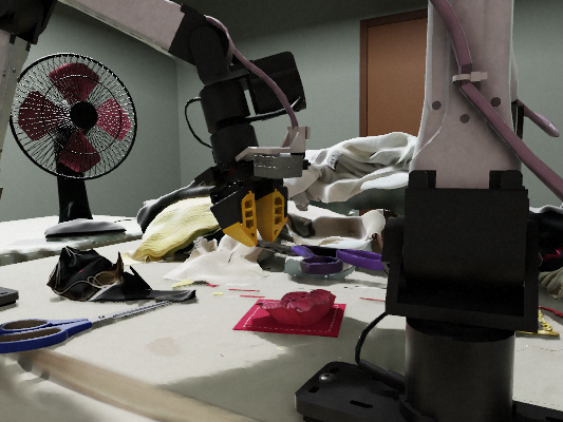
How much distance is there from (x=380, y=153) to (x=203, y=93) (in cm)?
30.6

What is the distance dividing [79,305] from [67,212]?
3.194ft

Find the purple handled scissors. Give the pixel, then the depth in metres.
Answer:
(322,264), 0.438 metres

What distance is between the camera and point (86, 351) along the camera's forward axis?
1.449ft

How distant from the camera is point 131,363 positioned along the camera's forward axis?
0.42 m

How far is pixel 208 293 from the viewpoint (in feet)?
2.07

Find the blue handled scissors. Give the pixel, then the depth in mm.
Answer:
(16,331), 468 mm

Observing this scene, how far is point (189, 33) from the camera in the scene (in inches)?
21.99

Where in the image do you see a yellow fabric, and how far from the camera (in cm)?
[166, 234], 86.2 cm

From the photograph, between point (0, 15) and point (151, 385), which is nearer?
point (151, 385)

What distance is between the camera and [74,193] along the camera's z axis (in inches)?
57.50

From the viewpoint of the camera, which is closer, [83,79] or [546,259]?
[546,259]

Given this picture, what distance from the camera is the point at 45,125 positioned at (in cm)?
139.3

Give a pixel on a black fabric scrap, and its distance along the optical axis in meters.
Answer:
[93, 282], 0.614 meters

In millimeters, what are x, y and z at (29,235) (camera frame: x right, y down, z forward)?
(-776, 76, 1448)

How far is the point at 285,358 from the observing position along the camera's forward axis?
1.399ft

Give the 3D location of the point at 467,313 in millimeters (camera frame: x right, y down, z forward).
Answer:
(106, 59, 278)

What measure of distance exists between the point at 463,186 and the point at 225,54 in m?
0.37

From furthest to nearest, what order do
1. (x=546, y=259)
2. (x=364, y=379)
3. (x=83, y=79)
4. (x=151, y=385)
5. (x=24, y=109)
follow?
(x=83, y=79) > (x=24, y=109) > (x=546, y=259) > (x=151, y=385) > (x=364, y=379)

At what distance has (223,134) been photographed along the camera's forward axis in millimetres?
569

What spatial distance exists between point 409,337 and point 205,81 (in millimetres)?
412
